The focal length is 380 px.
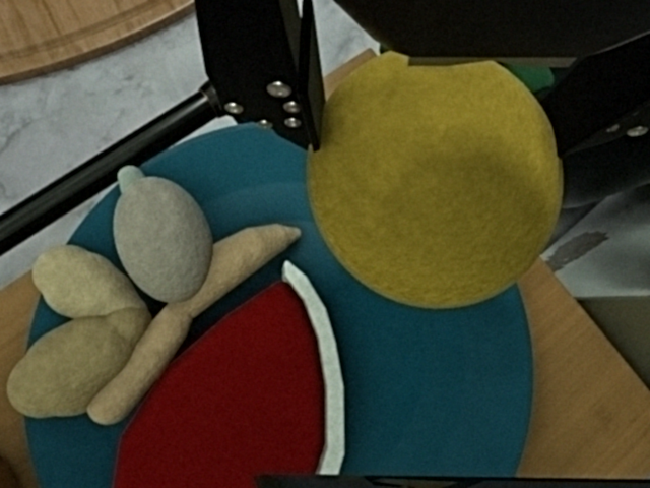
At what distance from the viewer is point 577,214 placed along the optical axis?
0.38 m

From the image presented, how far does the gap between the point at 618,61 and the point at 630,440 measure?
231 mm

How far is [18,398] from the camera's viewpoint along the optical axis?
0.16 metres

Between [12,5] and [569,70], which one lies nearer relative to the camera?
[569,70]

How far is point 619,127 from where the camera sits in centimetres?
10.6

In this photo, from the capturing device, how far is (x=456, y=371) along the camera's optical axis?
0.695 feet

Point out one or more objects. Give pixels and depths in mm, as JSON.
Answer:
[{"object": "plush toy", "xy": [178, 270], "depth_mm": 169}, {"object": "yellow plush fruit", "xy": [427, 207], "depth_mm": 110}]

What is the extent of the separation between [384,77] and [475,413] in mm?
178

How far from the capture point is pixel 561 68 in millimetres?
275

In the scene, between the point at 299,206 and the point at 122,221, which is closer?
the point at 122,221

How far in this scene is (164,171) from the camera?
0.21 metres

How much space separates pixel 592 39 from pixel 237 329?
0.540ft

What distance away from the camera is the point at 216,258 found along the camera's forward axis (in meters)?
0.18

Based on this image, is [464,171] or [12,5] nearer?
[464,171]

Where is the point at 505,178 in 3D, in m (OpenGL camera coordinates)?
(0.052, 0.019, -0.110)

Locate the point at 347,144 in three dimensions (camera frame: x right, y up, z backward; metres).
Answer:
(0.007, 0.030, -0.117)

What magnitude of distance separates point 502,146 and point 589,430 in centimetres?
20.3

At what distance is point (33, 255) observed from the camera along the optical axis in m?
0.33
